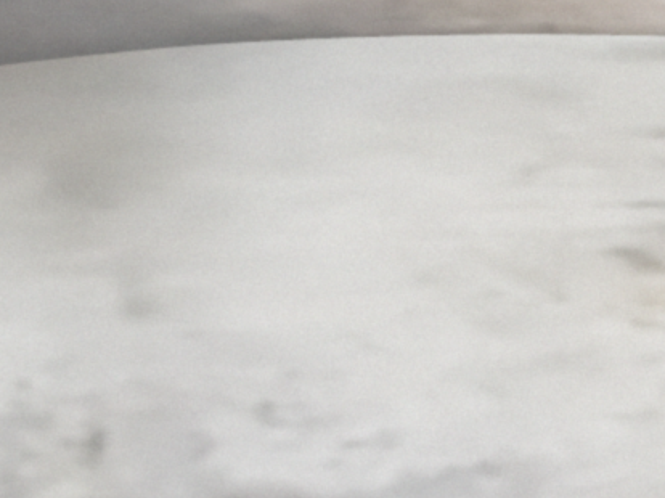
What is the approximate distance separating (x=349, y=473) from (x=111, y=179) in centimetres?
8.7

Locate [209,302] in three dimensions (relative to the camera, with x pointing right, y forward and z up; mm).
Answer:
(-26, 177, -12)

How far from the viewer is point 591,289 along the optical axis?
0.179 meters

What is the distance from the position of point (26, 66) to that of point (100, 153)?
37 millimetres

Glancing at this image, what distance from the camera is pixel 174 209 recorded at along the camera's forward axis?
186 mm

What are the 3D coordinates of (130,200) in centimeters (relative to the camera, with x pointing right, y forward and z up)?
(-4.6, 18.7, 1.1)

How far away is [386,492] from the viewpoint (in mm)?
160

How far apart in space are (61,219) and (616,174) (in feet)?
0.430

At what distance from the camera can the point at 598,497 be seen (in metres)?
0.159

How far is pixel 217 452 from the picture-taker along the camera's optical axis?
0.535ft

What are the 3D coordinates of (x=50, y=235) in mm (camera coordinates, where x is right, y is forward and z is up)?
(-64, 183, 3)

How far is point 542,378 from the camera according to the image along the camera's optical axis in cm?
17.1

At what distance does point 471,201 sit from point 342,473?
68 mm

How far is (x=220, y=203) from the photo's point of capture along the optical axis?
0.613 feet

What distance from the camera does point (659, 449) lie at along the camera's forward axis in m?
0.164

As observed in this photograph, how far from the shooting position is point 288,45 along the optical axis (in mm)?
209
